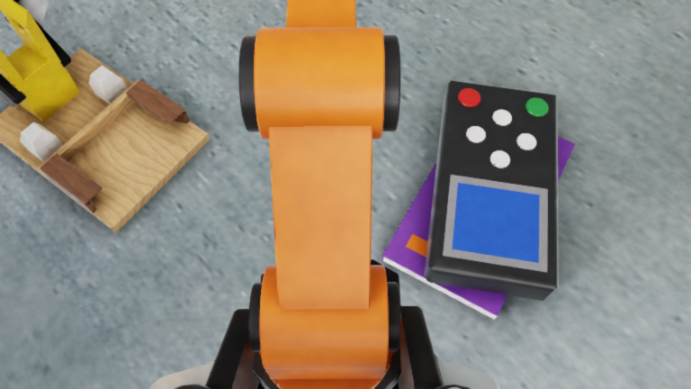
To grasp the controller near (480, 123), the jaws have to slide right.
Measured in the wrist cam image, the controller near (480, 123)'s vertical distance from the end effector's aim line is 3.3 cm up.
The fingertips would draw even with the controller near (480, 123) after a forward move of 15.7 cm.
